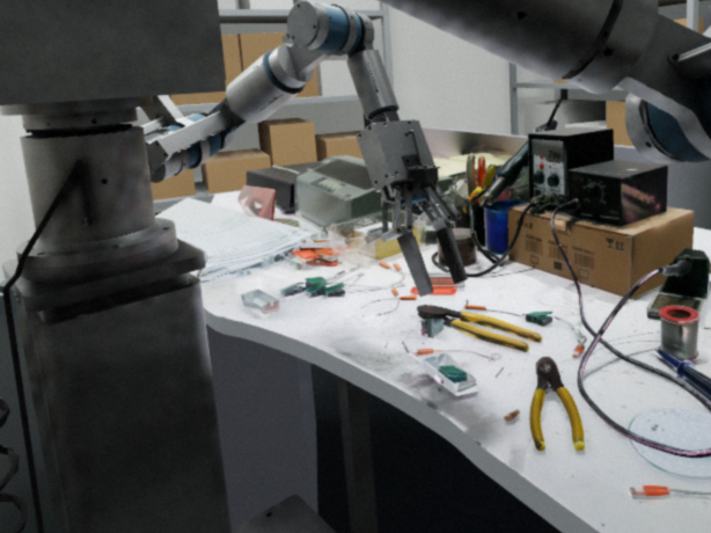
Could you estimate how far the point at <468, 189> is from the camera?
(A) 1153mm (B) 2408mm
A

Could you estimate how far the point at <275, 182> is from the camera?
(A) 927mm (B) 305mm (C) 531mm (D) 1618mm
D

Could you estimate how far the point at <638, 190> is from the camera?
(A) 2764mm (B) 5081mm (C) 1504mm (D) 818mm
D

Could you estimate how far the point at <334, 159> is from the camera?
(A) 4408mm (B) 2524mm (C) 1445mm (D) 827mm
C

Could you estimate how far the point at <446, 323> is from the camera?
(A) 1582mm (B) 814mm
B

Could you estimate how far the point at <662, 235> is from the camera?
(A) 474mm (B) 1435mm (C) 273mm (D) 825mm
D

